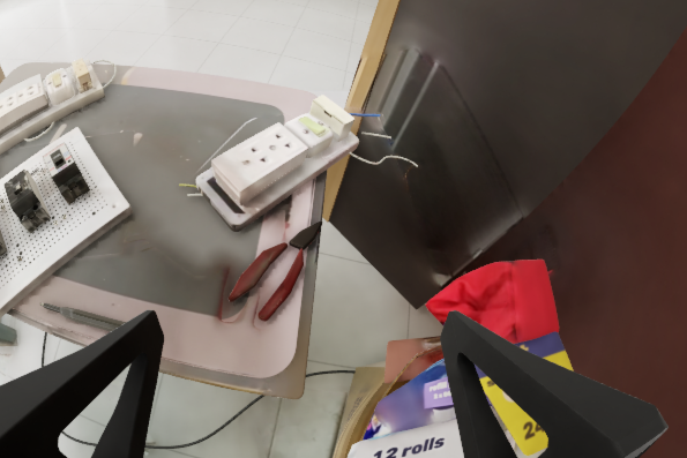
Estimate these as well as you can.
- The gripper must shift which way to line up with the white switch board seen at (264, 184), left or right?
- left
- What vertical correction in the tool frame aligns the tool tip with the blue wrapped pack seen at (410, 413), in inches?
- 12.3 inches down
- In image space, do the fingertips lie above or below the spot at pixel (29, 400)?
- above
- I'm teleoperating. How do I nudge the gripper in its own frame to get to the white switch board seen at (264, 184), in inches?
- 1.6 inches left; 1.7 inches down; 9.7 inches forward
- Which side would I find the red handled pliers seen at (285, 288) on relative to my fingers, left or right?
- left
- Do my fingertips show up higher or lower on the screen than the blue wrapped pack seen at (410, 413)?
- higher
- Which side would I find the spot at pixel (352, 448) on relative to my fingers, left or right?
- right
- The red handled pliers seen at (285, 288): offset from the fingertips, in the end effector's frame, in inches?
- 0.8 inches left; 4.7 inches down; 6.7 inches forward
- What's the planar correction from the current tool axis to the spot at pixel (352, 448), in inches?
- 2.0 inches right; 12.8 inches down
